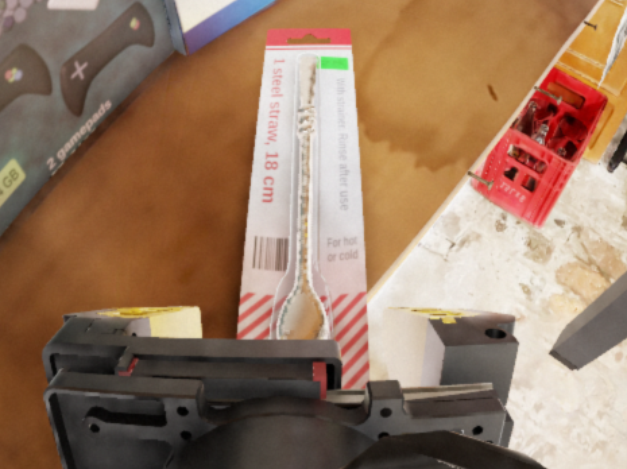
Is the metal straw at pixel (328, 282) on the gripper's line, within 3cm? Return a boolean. true
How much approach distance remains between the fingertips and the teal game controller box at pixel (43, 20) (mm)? 52
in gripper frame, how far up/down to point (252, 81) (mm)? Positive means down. -90
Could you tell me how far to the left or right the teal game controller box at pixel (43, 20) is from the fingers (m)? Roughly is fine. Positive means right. -0.12
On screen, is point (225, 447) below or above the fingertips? below
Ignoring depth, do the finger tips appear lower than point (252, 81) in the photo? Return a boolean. true
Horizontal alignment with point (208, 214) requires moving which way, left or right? left
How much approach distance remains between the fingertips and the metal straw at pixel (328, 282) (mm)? 35
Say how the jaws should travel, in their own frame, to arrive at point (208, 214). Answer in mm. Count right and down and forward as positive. [-41, -27, 64]
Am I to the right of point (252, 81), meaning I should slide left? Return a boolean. true
